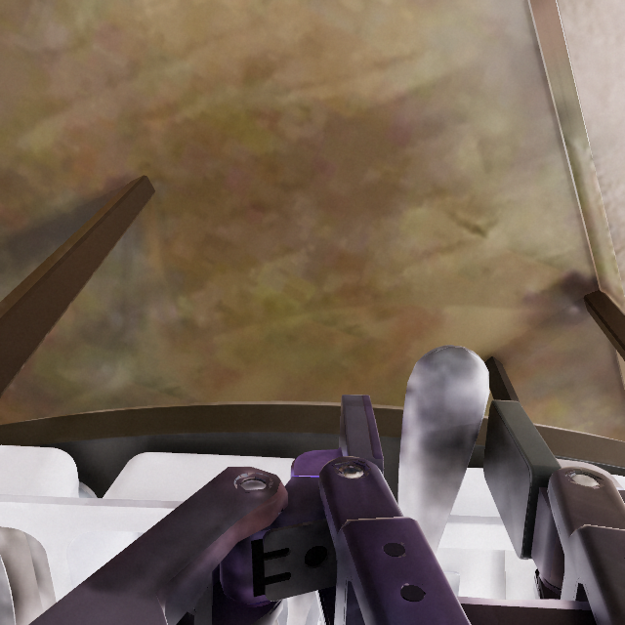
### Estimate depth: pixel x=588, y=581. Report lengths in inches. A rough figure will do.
4 in

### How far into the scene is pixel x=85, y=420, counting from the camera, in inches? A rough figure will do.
9 in

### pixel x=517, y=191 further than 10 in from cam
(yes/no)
Yes

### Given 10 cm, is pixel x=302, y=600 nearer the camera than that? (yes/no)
No

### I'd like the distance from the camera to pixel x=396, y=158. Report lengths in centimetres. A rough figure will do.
90 cm

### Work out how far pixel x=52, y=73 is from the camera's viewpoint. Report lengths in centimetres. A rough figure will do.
87 cm

